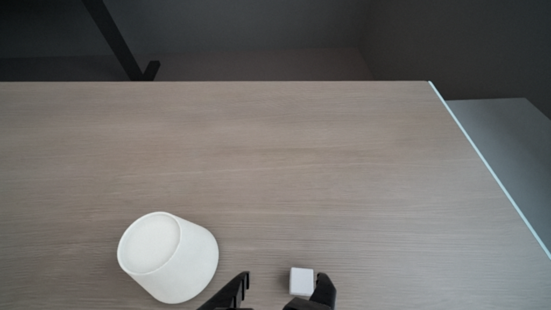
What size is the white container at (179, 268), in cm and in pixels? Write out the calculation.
True size ≈ 8.8 cm
Opposite edges: (134, 222), (206, 286)
Size in pixels = sqrt((206 - 134)^2 + (286 - 222)^2) = 96 px
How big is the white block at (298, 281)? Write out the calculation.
True size ≈ 2.0 cm
Opposite edges: (290, 281), (313, 282)
Size in pixels = sqrt((313 - 290)^2 + (282 - 281)^2) = 23 px
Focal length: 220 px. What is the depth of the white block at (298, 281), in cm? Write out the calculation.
Depth = focal length * true size / size in pixels = 220 * 2.0 / 23 = 19.1 cm
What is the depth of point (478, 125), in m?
0.609
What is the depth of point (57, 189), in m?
0.272
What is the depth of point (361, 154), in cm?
30.2
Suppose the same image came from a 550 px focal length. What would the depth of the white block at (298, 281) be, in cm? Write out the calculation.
Depth = focal length * true size / size in pixels = 550 * 2.0 / 23 = 47.8 cm
